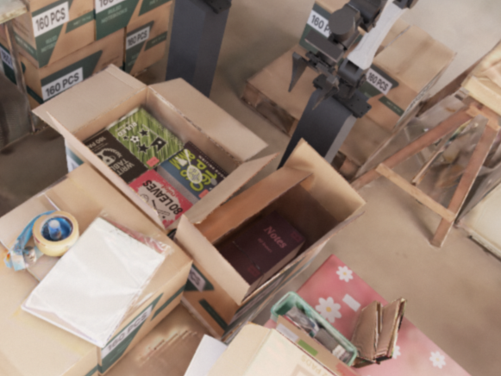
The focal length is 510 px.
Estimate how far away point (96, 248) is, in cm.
130.2
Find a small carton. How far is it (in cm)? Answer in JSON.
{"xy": [263, 360], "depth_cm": 112.9}
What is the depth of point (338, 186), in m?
1.496
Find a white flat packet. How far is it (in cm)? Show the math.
Position in the image: (115, 281)
Edges: (61, 327), (130, 228)
Size in the image = √((130 - 61)² + (327 - 228)²) = 121 px
Real size ≈ 30.5 cm
Depth = focal length × real size / size in the image = 510 × 30.5 / 121 = 128.6 cm
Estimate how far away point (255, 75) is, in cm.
266.3
